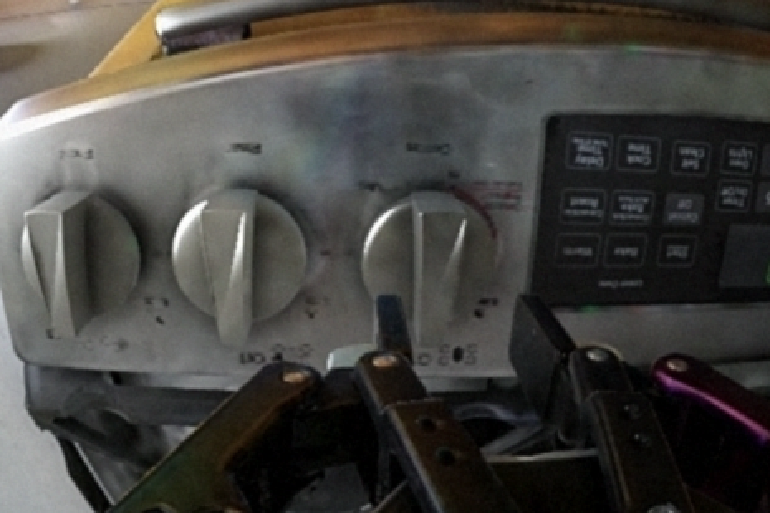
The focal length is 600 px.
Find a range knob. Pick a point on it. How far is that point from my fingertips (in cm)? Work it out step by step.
Where the fingertips would meet: pixel (454, 324), depth ≈ 17.2 cm
Range knob: pixel (447, 234), depth ≈ 19.8 cm
Forward = object depth - fingertip depth = 19.8 - 17.2 = 2.6 cm
Right of the fingertips ≈ 0.3 cm
Down from the fingertips ≈ -2.7 cm
Distance = sqrt(forward^2 + right^2 + down^2) = sqrt(2.6^2 + 0.3^2 + (-2.7)^2) = 3.8 cm
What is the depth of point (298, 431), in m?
0.116
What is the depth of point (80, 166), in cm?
22.6
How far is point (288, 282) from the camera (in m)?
0.225
